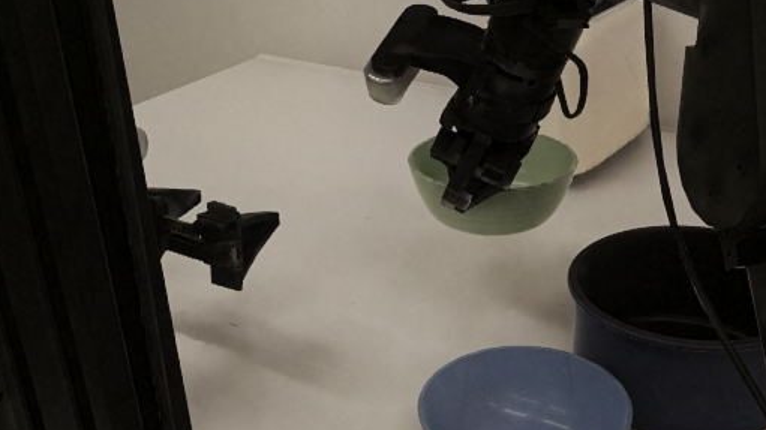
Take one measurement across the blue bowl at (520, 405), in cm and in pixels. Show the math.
True size ≈ 13.1 cm
Edges: (423, 428), (630, 428)
Apparent size = 630 - 423 = 207 px
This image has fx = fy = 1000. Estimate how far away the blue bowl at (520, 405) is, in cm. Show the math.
Distance = focal length × true size / apparent size = 1000 × 13.1 / 207 = 63.3 cm
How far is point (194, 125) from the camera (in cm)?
127.2
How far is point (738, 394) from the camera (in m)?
0.653
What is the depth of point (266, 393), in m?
0.755
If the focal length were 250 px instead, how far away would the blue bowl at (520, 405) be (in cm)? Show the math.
Distance = focal length × true size / apparent size = 250 × 13.1 / 207 = 15.8 cm
